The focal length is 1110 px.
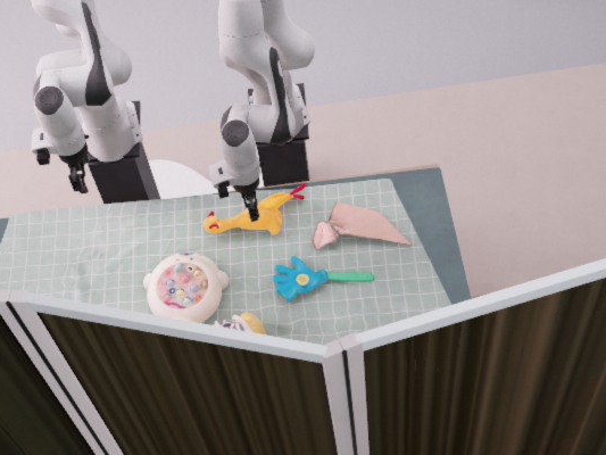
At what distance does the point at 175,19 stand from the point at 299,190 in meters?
1.652

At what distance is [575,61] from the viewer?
4.204 m

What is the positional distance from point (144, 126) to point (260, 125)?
1.493 m

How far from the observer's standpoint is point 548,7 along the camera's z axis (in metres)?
4.358

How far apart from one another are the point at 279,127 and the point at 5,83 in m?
1.959

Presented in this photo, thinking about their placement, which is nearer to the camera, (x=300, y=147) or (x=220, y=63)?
(x=300, y=147)

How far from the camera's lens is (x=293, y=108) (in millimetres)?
3173

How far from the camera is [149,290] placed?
296.3 centimetres

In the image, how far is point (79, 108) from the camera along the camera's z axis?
3072mm

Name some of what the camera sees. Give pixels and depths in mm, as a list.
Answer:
- pink cloth [349, 215]: 3072 mm
- orange rubber chicken [242, 220]: 3050 mm
- blue hand clapper [293, 282]: 2966 mm

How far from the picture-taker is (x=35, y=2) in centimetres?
267.8

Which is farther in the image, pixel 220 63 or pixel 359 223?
pixel 220 63

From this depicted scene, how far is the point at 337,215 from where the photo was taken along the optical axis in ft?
10.118

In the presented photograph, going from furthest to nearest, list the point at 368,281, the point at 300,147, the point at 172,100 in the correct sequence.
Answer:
1. the point at 172,100
2. the point at 300,147
3. the point at 368,281

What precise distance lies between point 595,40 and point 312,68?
3.580 feet

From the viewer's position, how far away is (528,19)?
14.214ft

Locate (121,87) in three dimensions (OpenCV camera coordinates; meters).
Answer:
(-0.709, -0.547, 4.309)

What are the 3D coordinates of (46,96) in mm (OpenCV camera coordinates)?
(-598, -306, 2571)
